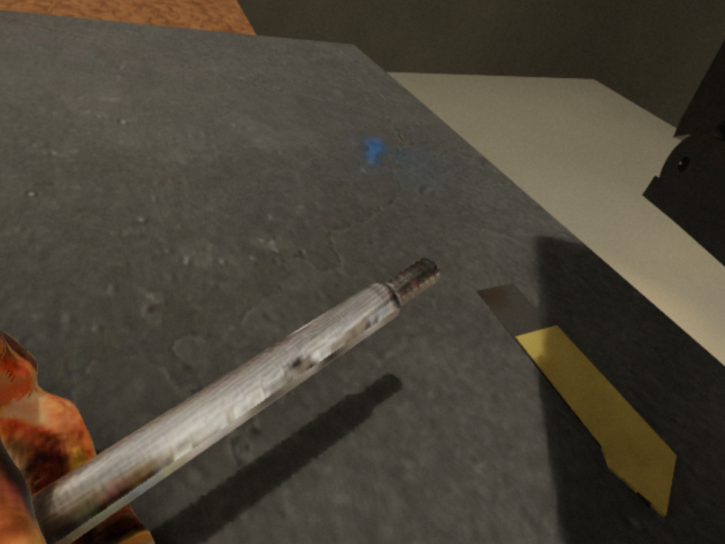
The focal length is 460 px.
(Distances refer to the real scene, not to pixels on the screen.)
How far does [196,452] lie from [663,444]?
122 millimetres

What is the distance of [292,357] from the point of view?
0.248 ft

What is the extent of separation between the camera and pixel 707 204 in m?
0.075

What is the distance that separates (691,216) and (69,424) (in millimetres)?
114

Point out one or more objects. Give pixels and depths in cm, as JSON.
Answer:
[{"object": "metal shaft", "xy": [257, 376], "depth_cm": 7.3}, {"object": "small scraper", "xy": [573, 385], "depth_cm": 13.4}]

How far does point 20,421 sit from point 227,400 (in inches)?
1.39

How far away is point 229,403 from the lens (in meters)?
0.070

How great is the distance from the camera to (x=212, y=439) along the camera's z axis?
0.226 ft

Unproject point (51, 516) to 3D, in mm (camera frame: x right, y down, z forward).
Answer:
(-39, 30, 58)

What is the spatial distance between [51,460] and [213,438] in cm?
3.2

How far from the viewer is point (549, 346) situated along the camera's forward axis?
0.473ft

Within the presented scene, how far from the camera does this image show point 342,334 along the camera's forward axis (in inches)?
3.15

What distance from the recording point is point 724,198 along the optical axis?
2.83 inches

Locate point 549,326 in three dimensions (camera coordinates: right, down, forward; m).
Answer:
(0.062, 0.018, 0.151)

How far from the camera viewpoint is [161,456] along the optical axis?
2.55 inches
